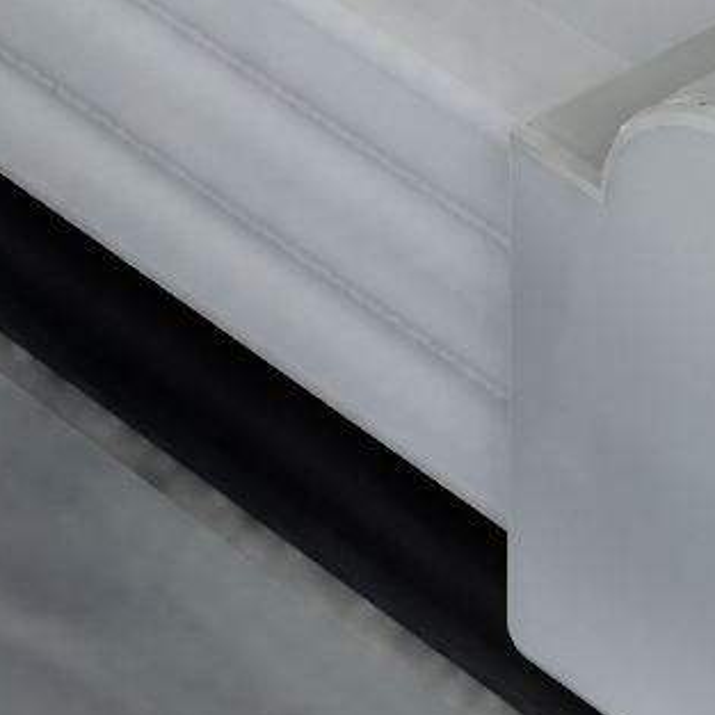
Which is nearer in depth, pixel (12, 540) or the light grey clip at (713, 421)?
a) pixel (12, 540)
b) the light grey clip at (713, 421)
b
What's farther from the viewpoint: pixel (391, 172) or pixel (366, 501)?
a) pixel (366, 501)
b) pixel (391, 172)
a
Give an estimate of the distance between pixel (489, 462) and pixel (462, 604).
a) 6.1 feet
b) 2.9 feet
b
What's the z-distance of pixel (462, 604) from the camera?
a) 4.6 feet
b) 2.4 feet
a
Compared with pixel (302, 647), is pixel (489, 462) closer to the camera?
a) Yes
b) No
a
